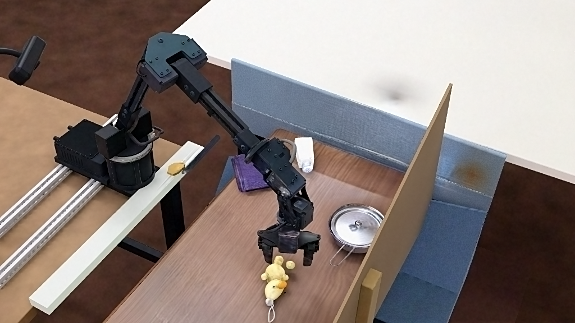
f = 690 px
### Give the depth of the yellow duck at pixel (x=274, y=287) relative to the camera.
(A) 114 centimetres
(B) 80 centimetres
(A)

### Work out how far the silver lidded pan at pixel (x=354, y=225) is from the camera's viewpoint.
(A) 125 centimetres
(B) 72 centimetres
(A)

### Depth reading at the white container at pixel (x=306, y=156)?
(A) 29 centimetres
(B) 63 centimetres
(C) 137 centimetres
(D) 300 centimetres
(C)

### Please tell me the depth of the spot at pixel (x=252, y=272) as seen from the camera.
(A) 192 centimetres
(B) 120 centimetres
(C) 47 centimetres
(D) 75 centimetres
(B)

